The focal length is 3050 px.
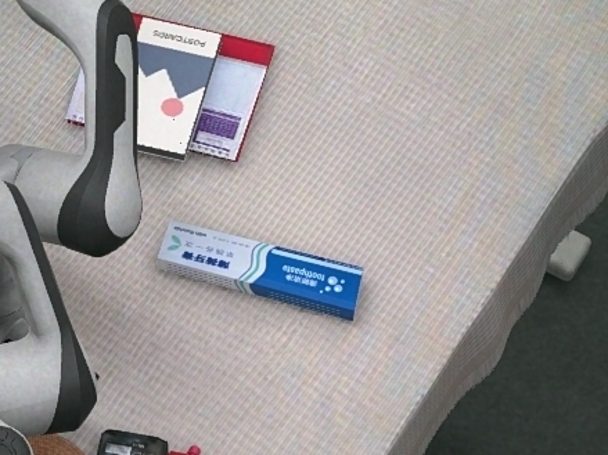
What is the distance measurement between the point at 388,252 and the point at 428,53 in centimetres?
27.7

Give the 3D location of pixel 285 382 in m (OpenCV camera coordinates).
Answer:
(-0.020, 0.171, 3.365)

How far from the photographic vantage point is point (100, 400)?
334.7 cm

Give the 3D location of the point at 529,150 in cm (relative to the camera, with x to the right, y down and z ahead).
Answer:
(26.1, -9.0, 353.0)

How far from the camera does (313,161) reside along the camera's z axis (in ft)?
11.527

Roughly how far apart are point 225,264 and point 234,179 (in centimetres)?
13.7

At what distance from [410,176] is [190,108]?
0.868ft

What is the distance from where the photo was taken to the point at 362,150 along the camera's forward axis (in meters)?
3.523

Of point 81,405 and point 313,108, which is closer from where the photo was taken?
point 81,405

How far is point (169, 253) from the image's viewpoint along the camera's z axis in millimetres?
3406

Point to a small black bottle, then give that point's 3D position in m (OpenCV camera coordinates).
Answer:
[118, 450], at (-0.199, 0.239, 3.279)

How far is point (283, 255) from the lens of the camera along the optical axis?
11.187ft

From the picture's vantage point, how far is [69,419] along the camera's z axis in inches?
118.17

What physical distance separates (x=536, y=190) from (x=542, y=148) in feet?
0.188

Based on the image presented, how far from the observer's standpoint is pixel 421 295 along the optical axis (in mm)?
3427

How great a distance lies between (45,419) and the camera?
2993 mm

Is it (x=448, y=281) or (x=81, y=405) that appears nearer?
(x=81, y=405)

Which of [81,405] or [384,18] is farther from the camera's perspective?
[384,18]
